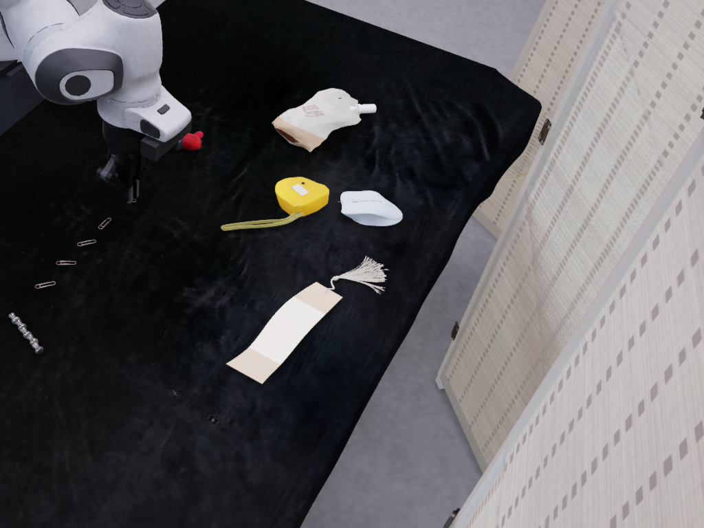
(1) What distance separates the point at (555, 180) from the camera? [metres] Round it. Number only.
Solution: 1.6
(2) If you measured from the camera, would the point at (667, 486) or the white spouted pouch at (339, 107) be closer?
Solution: point at (667, 486)
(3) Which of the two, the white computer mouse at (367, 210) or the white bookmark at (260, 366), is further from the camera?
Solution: white computer mouse
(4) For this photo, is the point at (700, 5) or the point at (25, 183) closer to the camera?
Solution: point at (700, 5)
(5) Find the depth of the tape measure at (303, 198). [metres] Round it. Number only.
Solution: 1.4
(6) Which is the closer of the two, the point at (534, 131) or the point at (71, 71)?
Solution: point at (71, 71)
